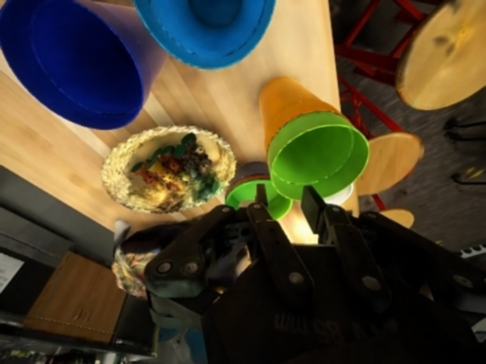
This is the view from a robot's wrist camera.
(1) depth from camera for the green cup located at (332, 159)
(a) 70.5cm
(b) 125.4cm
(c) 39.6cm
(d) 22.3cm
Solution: (d) 22.3cm
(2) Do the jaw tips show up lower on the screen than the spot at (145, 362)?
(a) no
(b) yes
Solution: (a) no
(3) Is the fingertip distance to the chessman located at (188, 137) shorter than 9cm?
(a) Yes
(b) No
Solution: (b) No
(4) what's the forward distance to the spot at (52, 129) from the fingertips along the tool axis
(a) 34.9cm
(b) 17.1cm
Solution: (b) 17.1cm
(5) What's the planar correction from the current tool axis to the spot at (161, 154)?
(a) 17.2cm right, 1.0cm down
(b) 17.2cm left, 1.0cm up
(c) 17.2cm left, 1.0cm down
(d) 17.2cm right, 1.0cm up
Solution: (c) 17.2cm left, 1.0cm down
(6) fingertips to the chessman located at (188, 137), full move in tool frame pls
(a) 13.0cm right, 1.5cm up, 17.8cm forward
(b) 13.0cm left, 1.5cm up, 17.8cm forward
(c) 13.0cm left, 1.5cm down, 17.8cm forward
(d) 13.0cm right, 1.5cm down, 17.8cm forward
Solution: (b) 13.0cm left, 1.5cm up, 17.8cm forward
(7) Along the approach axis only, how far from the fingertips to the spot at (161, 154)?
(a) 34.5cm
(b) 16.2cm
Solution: (b) 16.2cm
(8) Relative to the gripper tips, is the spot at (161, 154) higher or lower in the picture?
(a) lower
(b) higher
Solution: (b) higher
